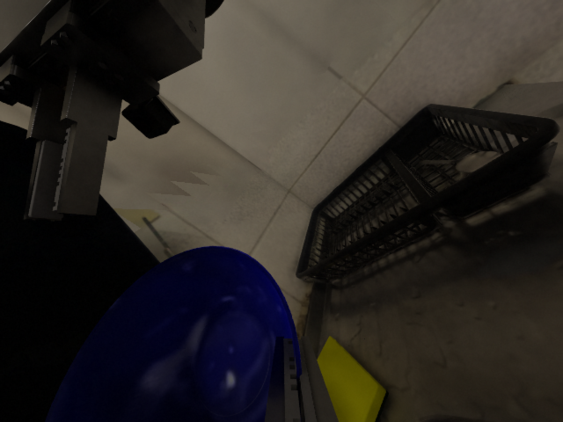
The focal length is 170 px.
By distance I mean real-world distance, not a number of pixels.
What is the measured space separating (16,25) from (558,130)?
0.412 metres

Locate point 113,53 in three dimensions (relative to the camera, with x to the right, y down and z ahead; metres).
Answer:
(-0.083, -0.078, 0.082)

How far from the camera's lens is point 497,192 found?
0.214 metres

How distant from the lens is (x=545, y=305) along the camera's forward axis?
16.0 cm

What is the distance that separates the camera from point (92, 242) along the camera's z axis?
0.205 metres

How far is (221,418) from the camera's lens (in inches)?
3.65

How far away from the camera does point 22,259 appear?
0.165 metres

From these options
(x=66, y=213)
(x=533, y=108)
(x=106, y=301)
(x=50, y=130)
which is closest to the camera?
(x=66, y=213)

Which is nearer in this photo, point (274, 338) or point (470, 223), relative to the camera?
point (274, 338)

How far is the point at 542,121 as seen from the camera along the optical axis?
0.562 ft

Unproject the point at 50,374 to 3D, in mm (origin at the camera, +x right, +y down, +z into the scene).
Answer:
(-226, 160, 163)

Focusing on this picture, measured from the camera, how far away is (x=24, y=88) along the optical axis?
96mm

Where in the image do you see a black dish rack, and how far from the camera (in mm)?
(469, 193), 217 mm

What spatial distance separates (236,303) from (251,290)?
0.063 ft

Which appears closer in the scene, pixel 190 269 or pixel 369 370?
pixel 190 269

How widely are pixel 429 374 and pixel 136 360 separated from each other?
29.7 cm

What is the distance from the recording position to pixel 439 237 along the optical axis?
0.947 feet

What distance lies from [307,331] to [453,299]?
0.861ft
